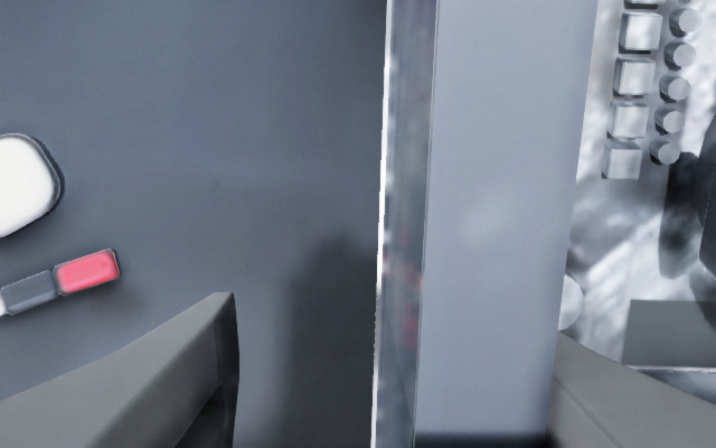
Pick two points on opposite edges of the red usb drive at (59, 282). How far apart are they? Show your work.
Actual size ≈ 1.7 cm
Edge pixels: (54, 267), (64, 295)
Size in pixels = √((64 - 54)² + (295 - 267)²) = 30 px
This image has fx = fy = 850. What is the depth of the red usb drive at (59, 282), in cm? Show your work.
Depth = focal length × actual size / size in pixels = 850 × 1.7 / 30 = 48.2 cm
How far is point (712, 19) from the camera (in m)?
0.229
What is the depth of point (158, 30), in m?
0.563
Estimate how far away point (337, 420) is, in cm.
45.6
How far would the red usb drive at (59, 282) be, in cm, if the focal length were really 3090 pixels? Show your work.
Depth = focal length × actual size / size in pixels = 3090 × 1.7 / 30 = 175.1 cm
